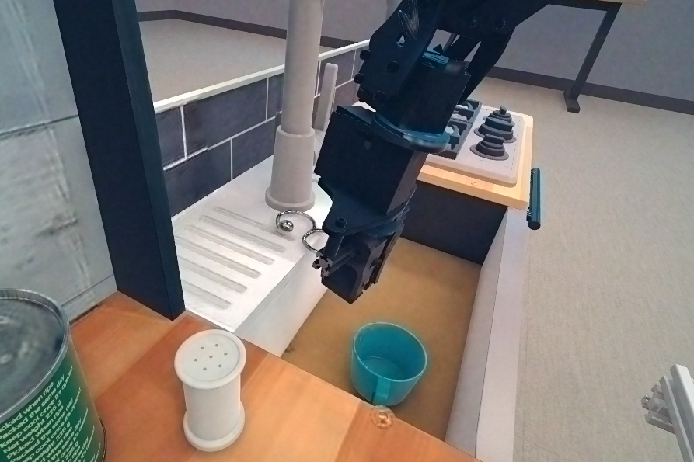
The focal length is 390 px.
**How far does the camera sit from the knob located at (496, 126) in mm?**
approximately 557 mm

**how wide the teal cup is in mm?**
approximately 59 mm

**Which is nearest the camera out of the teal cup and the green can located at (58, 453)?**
the green can

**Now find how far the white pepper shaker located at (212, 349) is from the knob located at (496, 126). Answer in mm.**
approximately 531 mm

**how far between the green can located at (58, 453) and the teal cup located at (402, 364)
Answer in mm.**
approximately 271 mm

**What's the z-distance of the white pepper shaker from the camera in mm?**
approximately 172 mm

